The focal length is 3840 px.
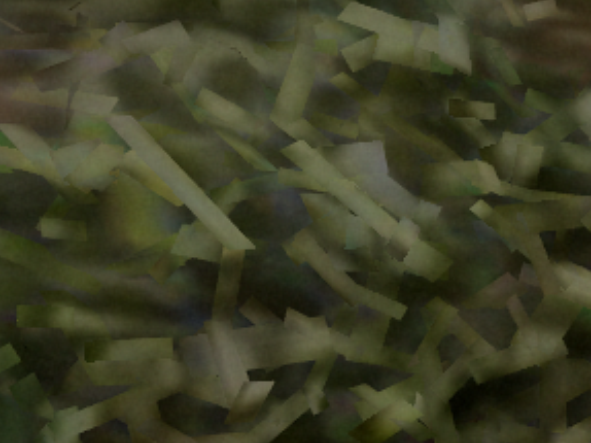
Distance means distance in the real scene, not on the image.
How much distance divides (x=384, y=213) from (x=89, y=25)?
55 millimetres

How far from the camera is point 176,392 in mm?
511

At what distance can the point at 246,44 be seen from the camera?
532 millimetres

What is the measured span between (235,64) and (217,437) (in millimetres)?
52

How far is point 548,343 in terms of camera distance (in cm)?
51.6

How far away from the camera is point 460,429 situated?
0.52 m

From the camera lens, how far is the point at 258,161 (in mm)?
518

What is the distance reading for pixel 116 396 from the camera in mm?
509

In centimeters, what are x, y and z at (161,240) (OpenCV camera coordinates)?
(-1.8, 0.2, 51.9)

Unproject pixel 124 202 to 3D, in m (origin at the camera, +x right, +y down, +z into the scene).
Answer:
(-0.023, -0.003, 0.521)

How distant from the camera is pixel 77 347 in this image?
1.682ft

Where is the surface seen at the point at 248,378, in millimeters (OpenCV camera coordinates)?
(-6, 21, 511)

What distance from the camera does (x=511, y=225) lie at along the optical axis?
513mm

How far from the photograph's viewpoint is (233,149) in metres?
0.52
